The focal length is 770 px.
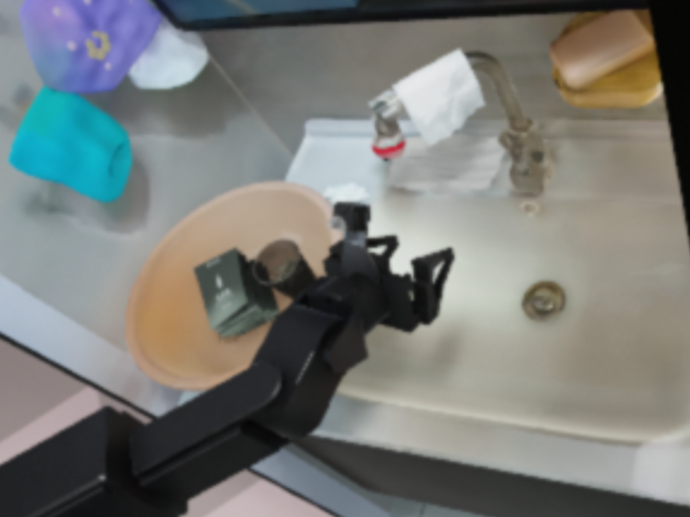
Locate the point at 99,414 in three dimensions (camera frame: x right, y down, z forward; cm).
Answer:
(-20.9, 13.6, 73.5)

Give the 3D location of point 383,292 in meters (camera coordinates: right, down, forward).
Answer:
(0.038, 0.033, 0.758)

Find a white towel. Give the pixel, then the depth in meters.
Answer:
[448, 104], 0.869 meters

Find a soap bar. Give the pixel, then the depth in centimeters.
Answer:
[609, 42], 79.7 centimeters

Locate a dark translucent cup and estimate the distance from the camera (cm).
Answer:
[280,275], 105.3 cm

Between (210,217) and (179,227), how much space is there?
42 millimetres

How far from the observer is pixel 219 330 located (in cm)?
107.0

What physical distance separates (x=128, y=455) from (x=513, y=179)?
0.557 metres

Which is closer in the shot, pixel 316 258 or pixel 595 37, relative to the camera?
pixel 595 37

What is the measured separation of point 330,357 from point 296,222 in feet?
1.442

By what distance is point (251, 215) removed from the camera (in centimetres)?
113.2

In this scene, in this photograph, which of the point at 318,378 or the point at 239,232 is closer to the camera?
the point at 318,378

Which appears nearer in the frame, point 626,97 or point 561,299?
point 626,97

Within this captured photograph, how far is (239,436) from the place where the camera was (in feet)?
2.260

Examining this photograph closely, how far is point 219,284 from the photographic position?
106.6 centimetres

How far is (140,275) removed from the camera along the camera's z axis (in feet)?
3.617

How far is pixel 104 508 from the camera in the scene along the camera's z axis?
2.301ft

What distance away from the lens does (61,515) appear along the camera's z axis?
69.7 cm

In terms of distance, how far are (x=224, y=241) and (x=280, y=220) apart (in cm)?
8.7

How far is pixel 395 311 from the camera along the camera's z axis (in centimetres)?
76.6
